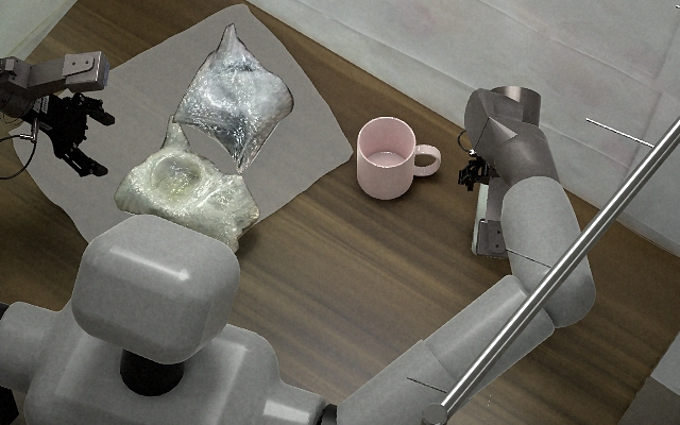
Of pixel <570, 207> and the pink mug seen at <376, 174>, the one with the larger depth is the pink mug seen at <376, 174>.
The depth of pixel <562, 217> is 2.60 meters.
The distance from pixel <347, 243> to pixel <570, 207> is 0.59 meters.
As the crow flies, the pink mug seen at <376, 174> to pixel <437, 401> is 0.66 meters.
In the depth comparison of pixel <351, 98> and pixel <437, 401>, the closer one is pixel <437, 401>.
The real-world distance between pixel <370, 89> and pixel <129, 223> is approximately 0.92 meters.
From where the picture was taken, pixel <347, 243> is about 3.16 meters away.
